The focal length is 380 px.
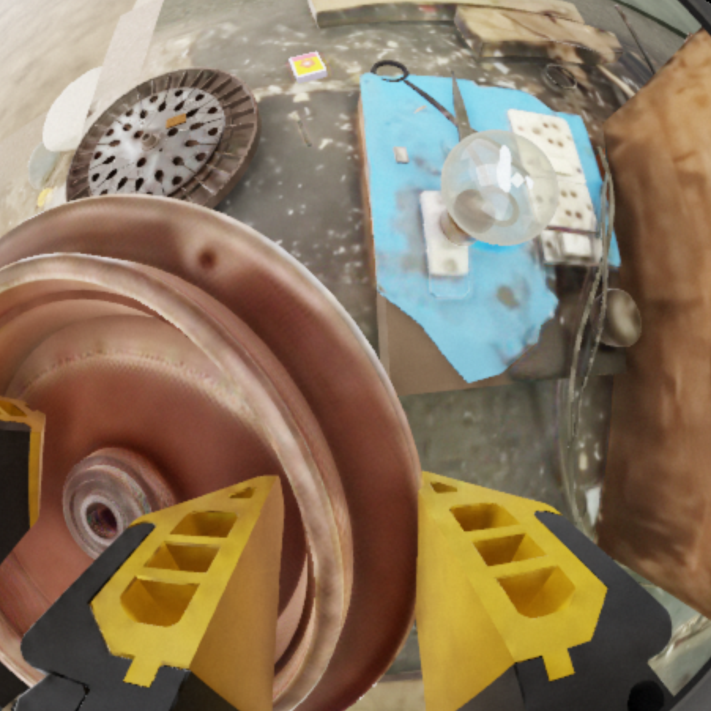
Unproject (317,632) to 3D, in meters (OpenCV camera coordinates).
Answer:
(-0.007, 0.055, 0.062)

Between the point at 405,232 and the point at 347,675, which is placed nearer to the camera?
the point at 347,675

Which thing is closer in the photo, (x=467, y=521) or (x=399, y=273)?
(x=467, y=521)

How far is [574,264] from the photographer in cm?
23.4

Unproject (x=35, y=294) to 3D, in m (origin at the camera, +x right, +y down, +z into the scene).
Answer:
(-0.075, -0.017, 0.067)

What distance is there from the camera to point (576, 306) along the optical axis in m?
0.235

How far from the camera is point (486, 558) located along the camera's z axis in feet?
0.196

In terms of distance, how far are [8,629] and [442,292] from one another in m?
0.262

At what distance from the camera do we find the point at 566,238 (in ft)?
0.733

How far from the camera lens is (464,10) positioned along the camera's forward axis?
281 millimetres

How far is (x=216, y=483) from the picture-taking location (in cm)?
9.9

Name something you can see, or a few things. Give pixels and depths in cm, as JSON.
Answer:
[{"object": "wooden plank", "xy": [428, 5], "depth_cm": 28.4}, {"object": "blue-topped rectangular block", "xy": [456, 251], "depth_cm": 22.1}, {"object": "dark metal scissors", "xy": [459, 103], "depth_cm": 23.7}]

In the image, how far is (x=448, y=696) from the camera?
1.86 inches

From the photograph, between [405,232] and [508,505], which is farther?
[405,232]

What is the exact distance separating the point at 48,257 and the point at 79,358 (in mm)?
47

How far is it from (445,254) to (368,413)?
6.71 inches

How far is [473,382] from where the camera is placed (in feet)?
0.737

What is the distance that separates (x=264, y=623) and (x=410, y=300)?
191mm
